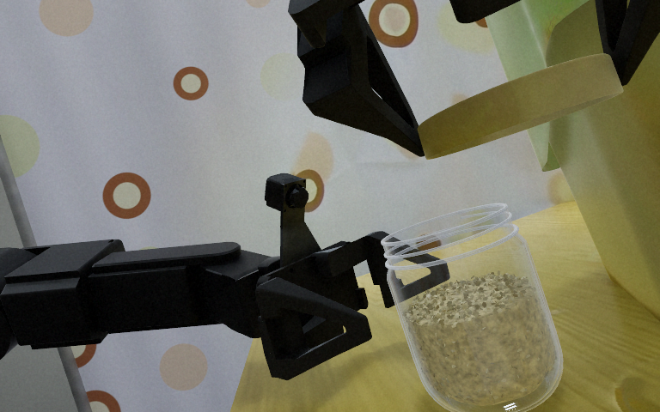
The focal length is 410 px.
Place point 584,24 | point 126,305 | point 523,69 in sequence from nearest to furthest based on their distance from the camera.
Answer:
point 584,24 < point 523,69 < point 126,305

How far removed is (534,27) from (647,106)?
74 millimetres

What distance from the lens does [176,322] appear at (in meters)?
0.423

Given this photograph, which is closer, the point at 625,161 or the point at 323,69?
the point at 323,69

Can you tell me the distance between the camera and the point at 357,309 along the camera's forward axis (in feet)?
1.237

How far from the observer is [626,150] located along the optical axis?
224 millimetres

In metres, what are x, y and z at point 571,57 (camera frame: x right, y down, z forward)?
(0.137, -0.084, 0.232)

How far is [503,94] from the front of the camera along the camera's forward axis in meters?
0.150

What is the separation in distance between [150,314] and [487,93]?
0.393 metres

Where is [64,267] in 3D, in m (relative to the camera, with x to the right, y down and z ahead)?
(-0.270, 0.062, 0.416)

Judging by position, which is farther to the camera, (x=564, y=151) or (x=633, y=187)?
(x=564, y=151)

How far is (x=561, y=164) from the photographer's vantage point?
35.5cm

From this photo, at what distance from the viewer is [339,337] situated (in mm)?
253

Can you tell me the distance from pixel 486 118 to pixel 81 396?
83.5cm

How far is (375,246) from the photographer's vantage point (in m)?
0.360

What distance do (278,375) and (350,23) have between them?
22.5 centimetres

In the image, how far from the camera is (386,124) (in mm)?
166
